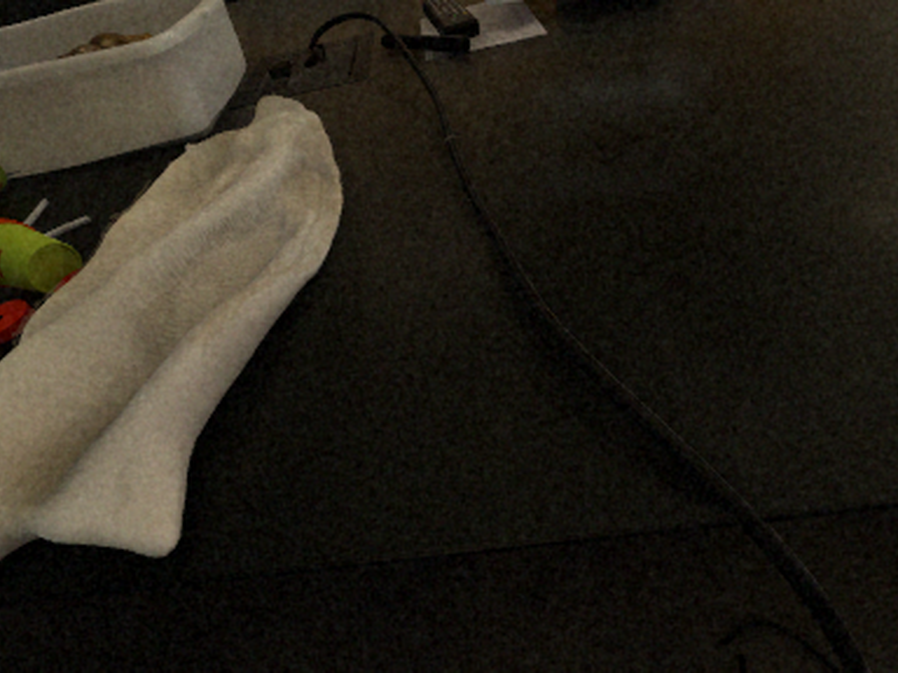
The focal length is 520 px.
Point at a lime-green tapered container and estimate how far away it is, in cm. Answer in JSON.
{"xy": [38, 272], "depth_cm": 34.3}
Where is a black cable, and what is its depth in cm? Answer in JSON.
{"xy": [571, 347], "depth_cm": 21.5}
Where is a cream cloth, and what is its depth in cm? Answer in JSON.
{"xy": [209, 262], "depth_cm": 29.8}
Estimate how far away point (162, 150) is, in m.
0.530
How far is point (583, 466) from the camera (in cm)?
19.5
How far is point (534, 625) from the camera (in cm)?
81.3
